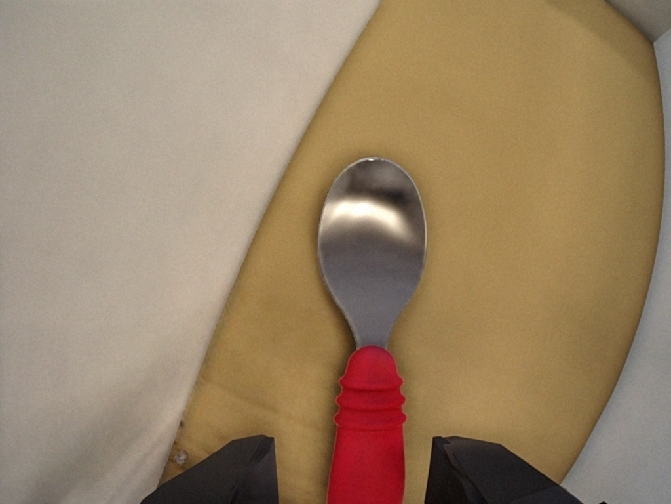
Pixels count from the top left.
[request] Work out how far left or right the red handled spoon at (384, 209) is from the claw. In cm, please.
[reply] Right: 0.9 cm.
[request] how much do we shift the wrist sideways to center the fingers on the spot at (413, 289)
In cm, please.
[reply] Right: 1.7 cm.
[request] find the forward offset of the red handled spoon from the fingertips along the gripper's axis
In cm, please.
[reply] Approximately 1.1 cm.
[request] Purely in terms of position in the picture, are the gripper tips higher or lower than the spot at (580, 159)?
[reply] Lower.
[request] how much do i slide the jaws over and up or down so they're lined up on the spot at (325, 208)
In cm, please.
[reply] Left: 0.7 cm, up: 7.0 cm.
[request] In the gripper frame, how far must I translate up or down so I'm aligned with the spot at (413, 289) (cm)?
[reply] Up: 4.8 cm.
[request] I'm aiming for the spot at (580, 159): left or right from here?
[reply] Right.
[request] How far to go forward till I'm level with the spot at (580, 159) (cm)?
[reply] Approximately 1.0 cm.
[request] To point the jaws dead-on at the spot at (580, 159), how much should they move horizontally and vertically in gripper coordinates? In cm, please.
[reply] Right: 8.4 cm, up: 9.2 cm.
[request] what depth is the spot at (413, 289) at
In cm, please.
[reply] Approximately 8.4 cm.
